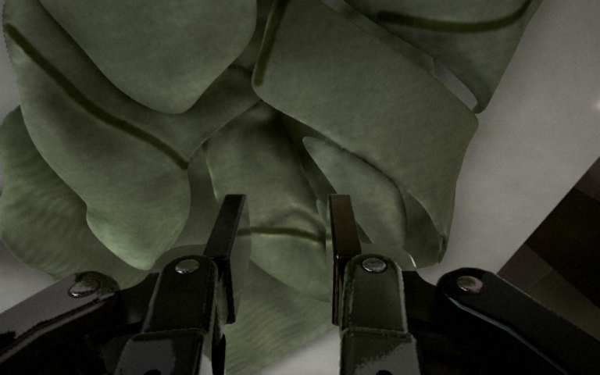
In this image, the depth of the surface at column 450, row 111 is roughly five inches.
In camera coordinates, the surface at column 221, row 258 has a depth of three inches.
The depth of the surface at column 126, row 5 is four inches.
The surface at column 116, row 83 appears at a camera distance of five inches.
